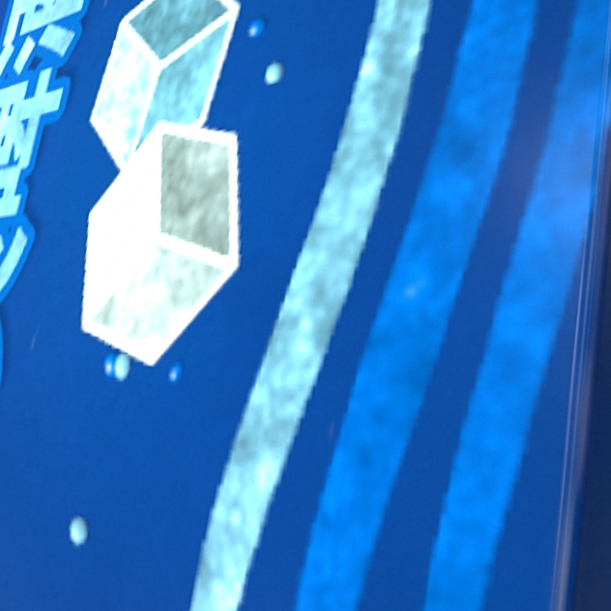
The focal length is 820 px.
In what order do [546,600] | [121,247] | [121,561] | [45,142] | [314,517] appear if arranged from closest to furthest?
[546,600], [314,517], [121,561], [121,247], [45,142]

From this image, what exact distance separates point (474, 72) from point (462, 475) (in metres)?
0.072

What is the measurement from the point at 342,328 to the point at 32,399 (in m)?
0.108

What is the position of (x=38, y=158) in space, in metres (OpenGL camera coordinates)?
(-0.083, 0.046, -0.256)

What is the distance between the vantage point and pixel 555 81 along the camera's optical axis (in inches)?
5.36

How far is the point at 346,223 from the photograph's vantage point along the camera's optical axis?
162 millimetres

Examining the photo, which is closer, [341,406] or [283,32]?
[341,406]

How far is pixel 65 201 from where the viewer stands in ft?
0.784

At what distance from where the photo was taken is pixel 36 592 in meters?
0.204

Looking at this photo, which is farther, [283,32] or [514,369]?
[283,32]

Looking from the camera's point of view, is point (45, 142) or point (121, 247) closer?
point (121, 247)

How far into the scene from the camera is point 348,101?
169 millimetres

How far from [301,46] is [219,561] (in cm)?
11.1

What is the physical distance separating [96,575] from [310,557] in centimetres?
6.5

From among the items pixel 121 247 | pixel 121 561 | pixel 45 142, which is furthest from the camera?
pixel 45 142

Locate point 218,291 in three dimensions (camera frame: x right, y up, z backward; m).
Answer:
(-0.019, 0.003, -0.184)

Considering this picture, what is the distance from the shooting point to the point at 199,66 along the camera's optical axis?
209 millimetres

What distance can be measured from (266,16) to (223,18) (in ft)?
0.055

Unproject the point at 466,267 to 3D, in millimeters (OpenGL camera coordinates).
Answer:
(28, 7, -140)

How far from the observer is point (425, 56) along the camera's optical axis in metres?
0.157

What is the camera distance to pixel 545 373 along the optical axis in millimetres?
126

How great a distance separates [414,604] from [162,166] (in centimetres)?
12.6

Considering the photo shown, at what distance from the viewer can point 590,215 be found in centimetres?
12.7
